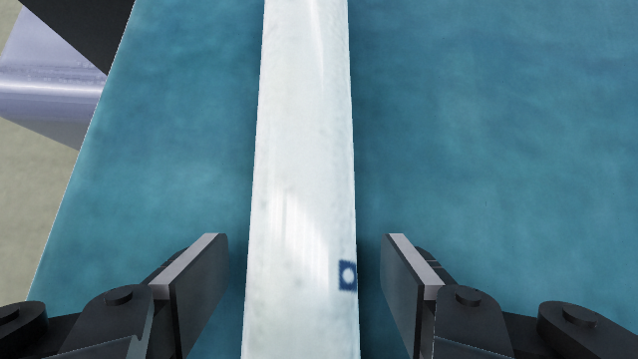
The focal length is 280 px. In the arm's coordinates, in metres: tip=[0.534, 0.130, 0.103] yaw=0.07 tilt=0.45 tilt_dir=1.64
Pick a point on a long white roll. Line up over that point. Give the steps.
Long white roll: pixel (297, 71)
Spot straight below the gripper: (305, 259)
Offset right in the image ≈ -0.002 m
Offset up in the image ≈ 0.065 m
Image right, in the arm's axes = (cos(yaw), sin(yaw)) = (cos(0.07), sin(0.07)) = (0.998, 0.070)
Image up, in the arm's axes = (-sin(yaw), cos(yaw)) = (-0.070, 0.998)
Move = offset right * image right + offset up * image up = -0.002 * (0.998, 0.070) + 0.065 * (-0.070, 0.998) = (-0.007, 0.065) m
Goal = tip + move = (0.534, 0.130) + (-0.007, 0.065) = (0.527, 0.195) m
Length of the move = sqrt((-0.007)^2 + 0.065^2) = 0.065 m
Lined up before the move (within 0.02 m)? 0.065 >= 0.02, so no
